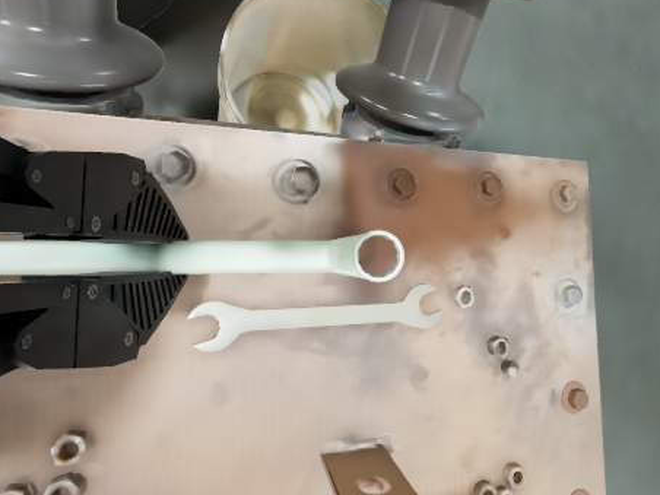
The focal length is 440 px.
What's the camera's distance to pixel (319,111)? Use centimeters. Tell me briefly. Close to 98.7 cm.
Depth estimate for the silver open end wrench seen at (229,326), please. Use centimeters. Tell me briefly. Approximately 25.8 cm.
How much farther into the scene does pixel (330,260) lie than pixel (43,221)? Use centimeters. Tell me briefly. Around 7.2 cm, I think.
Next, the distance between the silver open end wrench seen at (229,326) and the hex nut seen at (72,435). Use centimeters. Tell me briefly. About 8.7 cm.
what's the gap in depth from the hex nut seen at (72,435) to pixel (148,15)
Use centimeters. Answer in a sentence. Depth difference is 53.8 cm.
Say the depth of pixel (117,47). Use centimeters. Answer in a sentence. The camera is 27.7 cm from pixel (117,47).
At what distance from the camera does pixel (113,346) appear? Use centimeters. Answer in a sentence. That's 14.9 cm.
